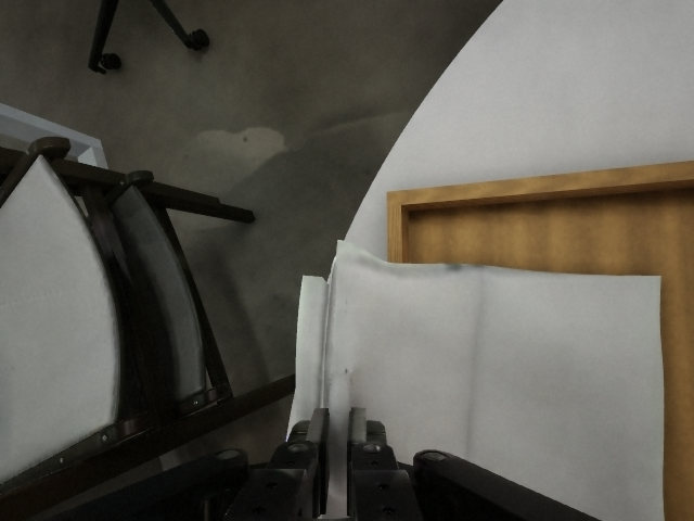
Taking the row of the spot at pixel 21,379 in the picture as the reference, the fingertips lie below it.
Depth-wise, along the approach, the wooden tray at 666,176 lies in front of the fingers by 0.8 centimeters.
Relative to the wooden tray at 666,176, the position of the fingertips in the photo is lower.
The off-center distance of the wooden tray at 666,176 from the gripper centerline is 14.1 centimeters to the right.
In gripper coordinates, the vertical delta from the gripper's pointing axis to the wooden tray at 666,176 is 10.6 centimeters up.
